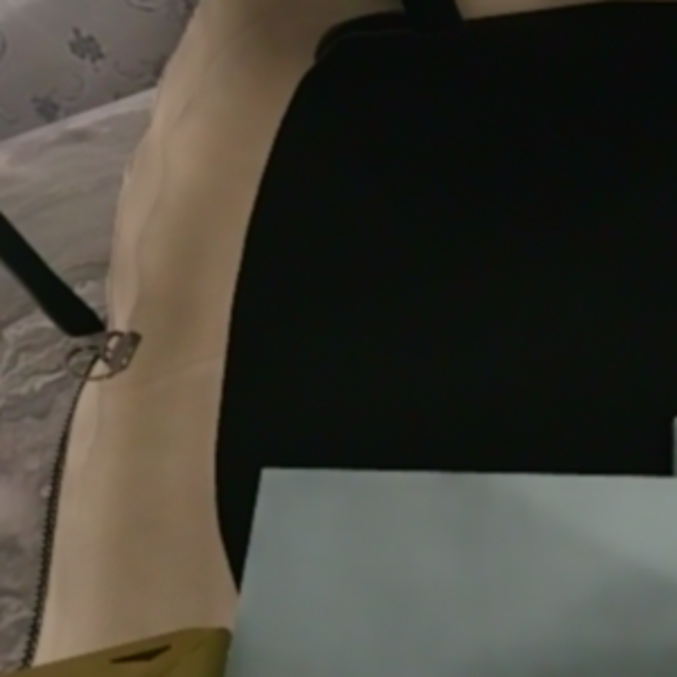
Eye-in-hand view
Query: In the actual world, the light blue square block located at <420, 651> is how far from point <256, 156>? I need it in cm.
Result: 22.0 cm
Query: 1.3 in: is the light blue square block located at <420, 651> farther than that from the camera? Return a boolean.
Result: true
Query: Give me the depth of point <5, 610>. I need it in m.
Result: 0.184 m
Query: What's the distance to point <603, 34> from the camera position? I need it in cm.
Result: 27.6 cm
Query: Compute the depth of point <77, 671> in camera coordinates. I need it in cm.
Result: 7.9 cm
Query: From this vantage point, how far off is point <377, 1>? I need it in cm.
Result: 31.7 cm
